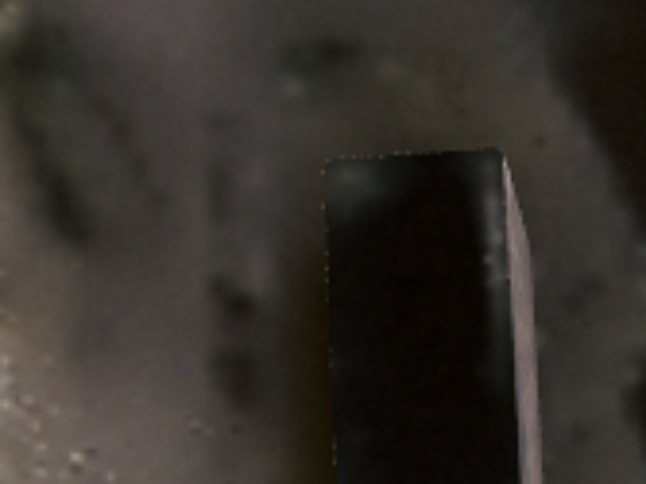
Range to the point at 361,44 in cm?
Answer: 54.0 cm
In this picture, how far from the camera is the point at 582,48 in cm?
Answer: 54.1 cm
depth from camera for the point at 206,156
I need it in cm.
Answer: 53.6 cm
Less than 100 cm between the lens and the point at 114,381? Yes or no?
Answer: Yes
